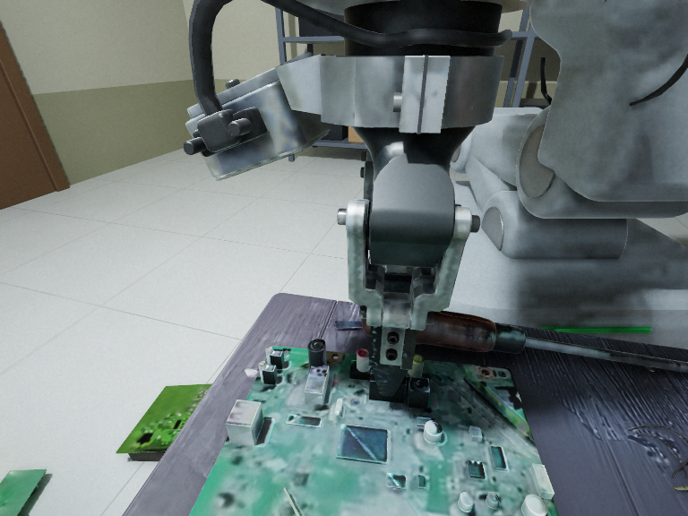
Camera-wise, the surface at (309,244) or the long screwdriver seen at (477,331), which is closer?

The long screwdriver seen at (477,331).

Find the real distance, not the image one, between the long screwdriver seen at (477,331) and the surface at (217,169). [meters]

Approximately 0.200 m.

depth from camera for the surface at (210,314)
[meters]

Approximately 0.877 m.

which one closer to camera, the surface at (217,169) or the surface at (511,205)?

The surface at (217,169).

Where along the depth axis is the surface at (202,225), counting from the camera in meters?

Approximately 1.341 m.

